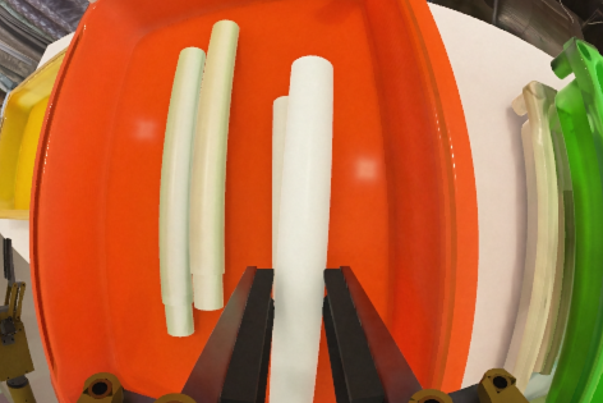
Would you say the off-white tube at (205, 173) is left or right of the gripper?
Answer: Left, judging by the image.
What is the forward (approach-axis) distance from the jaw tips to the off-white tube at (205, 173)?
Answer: That'd be 6.4 centimeters.
